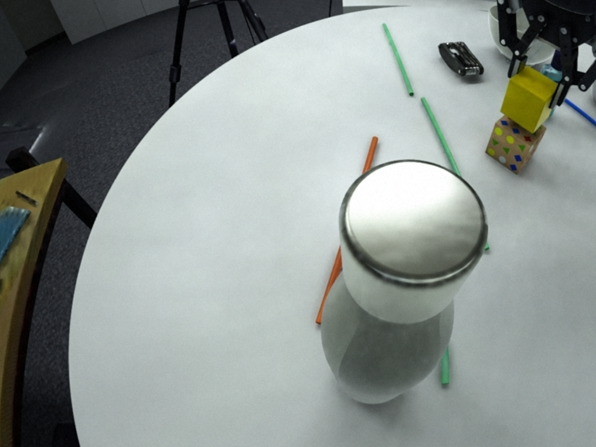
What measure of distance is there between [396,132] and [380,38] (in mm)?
274

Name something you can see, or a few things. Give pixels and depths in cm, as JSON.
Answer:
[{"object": "yellow cube", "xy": [531, 108], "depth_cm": 29.9}]

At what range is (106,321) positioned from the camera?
35.0 cm

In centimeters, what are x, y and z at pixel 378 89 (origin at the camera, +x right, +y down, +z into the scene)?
(12.3, -20.7, 49.4)

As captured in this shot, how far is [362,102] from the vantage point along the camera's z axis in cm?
48.1

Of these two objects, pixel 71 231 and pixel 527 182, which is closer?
pixel 527 182

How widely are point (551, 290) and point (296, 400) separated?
28.1 centimetres

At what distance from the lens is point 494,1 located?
2.185 feet

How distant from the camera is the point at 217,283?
35.9cm

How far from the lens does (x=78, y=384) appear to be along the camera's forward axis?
31.1cm

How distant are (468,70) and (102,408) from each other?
681mm

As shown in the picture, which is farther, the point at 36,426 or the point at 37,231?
the point at 36,426

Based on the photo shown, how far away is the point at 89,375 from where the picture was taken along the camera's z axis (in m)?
0.316

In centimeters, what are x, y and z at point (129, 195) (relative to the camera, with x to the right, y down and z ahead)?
(-24.0, -3.7, 44.9)

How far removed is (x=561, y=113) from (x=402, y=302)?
0.558 m

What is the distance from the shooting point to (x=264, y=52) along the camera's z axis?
602mm

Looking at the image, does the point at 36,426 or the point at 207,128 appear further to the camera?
the point at 36,426

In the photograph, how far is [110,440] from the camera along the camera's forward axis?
27.5 cm
